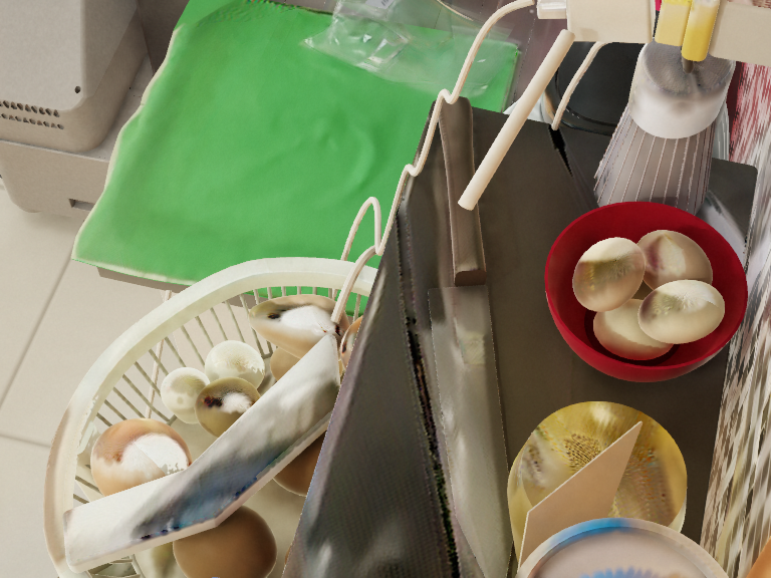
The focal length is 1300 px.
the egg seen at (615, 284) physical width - 2.0 in
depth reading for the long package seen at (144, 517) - 35.0 in
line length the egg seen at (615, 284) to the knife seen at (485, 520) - 6.5 in
